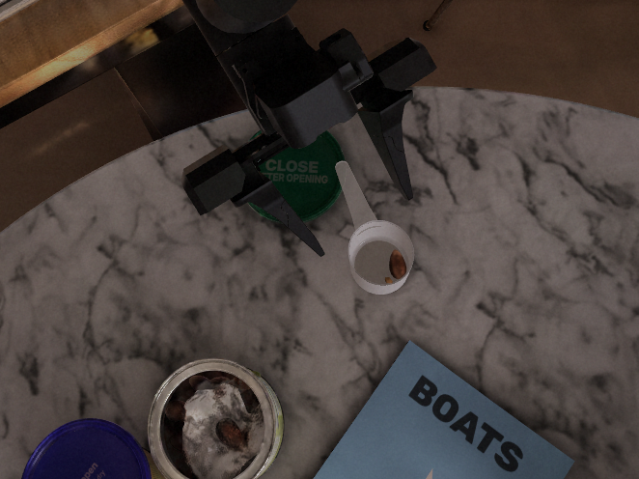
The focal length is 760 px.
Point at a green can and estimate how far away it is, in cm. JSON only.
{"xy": [210, 402], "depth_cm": 52.5}
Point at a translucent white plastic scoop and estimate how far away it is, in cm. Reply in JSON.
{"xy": [363, 258], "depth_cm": 58.7}
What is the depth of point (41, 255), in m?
0.618
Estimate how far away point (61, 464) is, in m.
0.498
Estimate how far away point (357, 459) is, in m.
0.532
